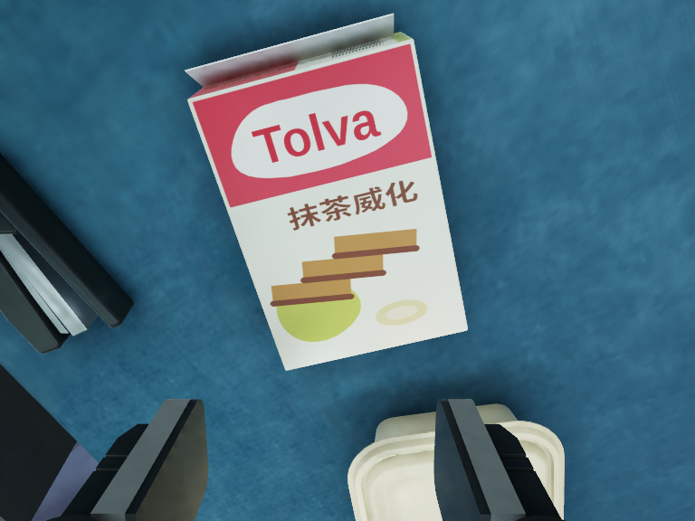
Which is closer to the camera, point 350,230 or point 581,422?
point 350,230

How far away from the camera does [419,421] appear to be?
36.9 centimetres

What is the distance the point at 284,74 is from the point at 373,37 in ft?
0.169

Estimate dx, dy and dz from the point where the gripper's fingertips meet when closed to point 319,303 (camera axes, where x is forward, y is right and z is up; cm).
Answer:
(17.6, -0.8, 1.7)

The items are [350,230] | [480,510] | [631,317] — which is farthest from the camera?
[631,317]

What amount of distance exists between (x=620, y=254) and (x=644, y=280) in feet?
0.083

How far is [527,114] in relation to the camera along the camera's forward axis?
0.979 feet

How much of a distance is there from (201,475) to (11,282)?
24.2 cm

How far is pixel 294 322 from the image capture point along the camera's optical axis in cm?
29.7

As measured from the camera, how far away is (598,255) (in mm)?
334

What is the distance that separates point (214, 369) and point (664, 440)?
1.028 feet

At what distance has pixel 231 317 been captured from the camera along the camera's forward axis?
34.7cm

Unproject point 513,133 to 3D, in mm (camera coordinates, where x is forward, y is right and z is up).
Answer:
(302, 88, 68)

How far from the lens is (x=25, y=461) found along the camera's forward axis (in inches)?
18.00

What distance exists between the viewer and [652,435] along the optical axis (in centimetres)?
39.4

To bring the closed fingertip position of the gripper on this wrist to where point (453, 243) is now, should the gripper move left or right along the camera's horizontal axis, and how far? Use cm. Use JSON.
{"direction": "right", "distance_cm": 6.7}

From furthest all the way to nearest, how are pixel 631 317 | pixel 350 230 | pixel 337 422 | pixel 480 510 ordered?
pixel 337 422
pixel 631 317
pixel 350 230
pixel 480 510

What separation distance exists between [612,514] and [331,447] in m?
0.221

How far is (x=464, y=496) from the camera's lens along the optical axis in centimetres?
9.2

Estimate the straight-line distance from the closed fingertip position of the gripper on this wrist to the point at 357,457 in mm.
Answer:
237

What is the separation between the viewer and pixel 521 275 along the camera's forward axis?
339mm

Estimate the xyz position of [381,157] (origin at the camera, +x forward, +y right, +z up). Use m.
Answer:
(0.260, 0.016, 0.047)

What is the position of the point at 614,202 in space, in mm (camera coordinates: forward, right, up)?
(320, 151, 33)

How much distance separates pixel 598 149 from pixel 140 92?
243mm

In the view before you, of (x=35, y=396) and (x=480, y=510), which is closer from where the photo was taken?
(x=480, y=510)

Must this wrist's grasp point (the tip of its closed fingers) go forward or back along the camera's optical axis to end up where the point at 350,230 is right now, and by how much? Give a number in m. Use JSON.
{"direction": "forward", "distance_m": 0.159}

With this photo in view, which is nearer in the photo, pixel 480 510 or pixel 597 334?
pixel 480 510
